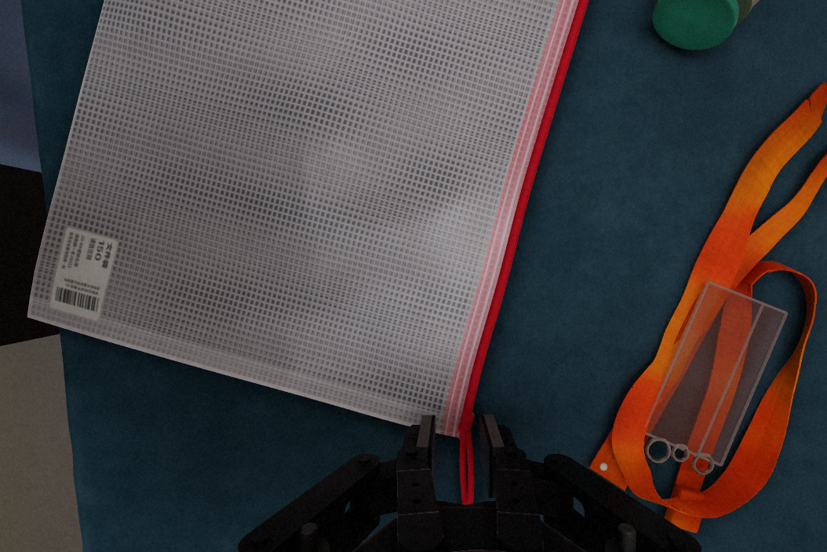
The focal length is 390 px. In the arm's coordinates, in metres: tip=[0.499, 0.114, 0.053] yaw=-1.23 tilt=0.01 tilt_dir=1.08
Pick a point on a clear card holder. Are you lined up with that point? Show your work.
Clear card holder: pixel (721, 327)
Going straight down, the gripper lands at: (457, 427)
Error right in the image ≈ 0.140 m
Error up in the image ≈ 0.054 m
Image right, in the arm's axes = (cos(yaw), sin(yaw)) = (cos(-1.23), sin(-1.23)) = (0.334, -0.942)
Image up, in the arm's axes = (-sin(yaw), cos(yaw)) = (0.942, 0.334)
Move = error right × image right + error up × image up = 0.140 × (0.334, -0.942) + 0.054 × (0.942, 0.334) = (0.098, -0.114) m
New position = tip + move = (0.499, 0.114) + (0.098, -0.114) = (0.597, 0.000) m
Distance to move = √(0.098² + (-0.114)²) = 0.150 m
Lined up (within 0.02 m)? 0.150 ≥ 0.02, so no
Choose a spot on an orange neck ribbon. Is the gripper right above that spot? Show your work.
Orange neck ribbon: pixel (748, 466)
Going straight down, the gripper lands at: (457, 427)
Error right in the image ≈ 0.154 m
Error up in the image ≈ -0.020 m
Image right, in the arm's axes = (cos(yaw), sin(yaw)) = (cos(-1.23), sin(-1.23)) = (0.334, -0.942)
Image up, in the arm's axes = (-sin(yaw), cos(yaw)) = (0.942, 0.334)
Move = error right × image right + error up × image up = 0.154 × (0.334, -0.942) + (-0.020) × (0.942, 0.334) = (0.033, -0.152) m
New position = tip + move = (0.499, 0.114) + (0.033, -0.152) = (0.532, -0.038) m
Distance to move = √(0.033² + (-0.152)²) = 0.156 m
Lined up (within 0.02 m)? 0.156 ≥ 0.02, so no
